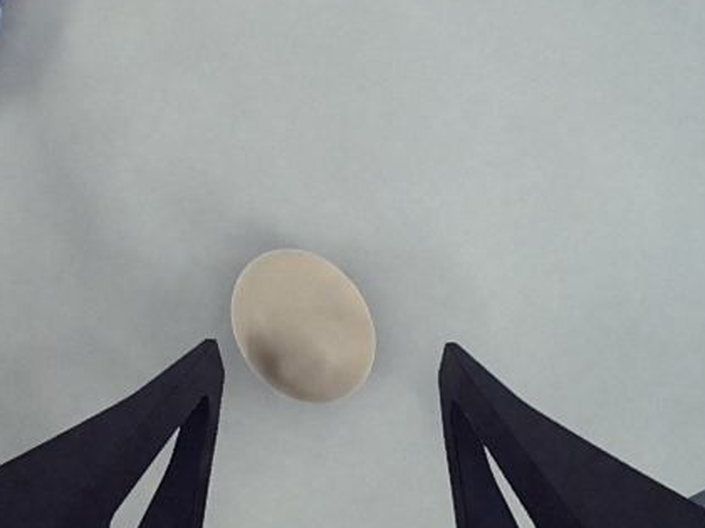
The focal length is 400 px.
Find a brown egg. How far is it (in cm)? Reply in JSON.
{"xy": [287, 347], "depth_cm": 10.1}
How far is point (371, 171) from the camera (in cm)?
15.4
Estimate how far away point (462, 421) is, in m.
0.087
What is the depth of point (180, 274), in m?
0.144
